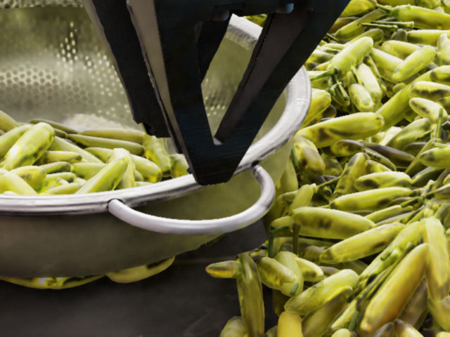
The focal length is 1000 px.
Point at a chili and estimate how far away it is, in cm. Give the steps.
Pixel: (31, 142)
Opposite edges: (18, 139), (37, 159)
Size in the image = sqrt((37 - 18)^2 + (159 - 139)^2) = 28 px
True size: about 1.4 cm
Depth = focal length * true size / size in the image = 1000 * 1.4 / 28 = 50.0 cm
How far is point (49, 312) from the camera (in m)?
0.450
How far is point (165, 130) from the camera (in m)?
0.338
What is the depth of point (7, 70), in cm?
58.4
